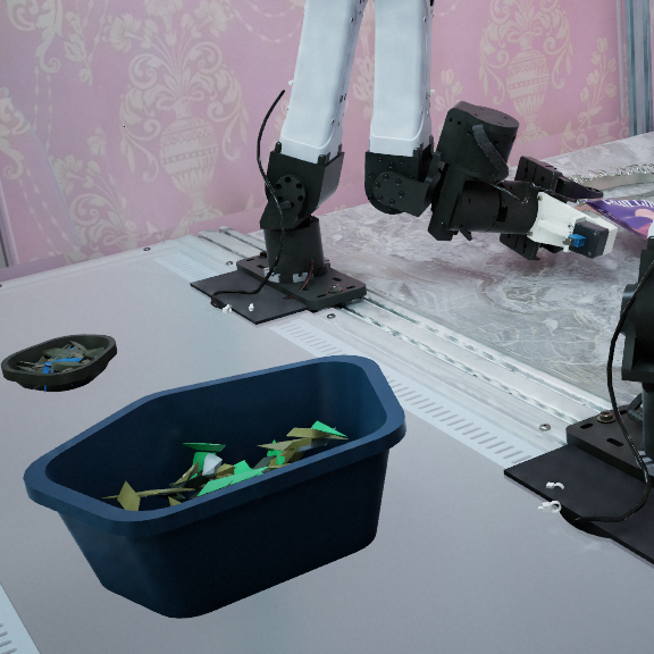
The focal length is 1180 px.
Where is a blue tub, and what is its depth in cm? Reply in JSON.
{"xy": [263, 511], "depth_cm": 72.0}
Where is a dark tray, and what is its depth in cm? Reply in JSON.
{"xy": [49, 366], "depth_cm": 112.1}
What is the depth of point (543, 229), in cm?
125.6
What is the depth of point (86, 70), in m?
1.460
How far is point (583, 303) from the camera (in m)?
1.177
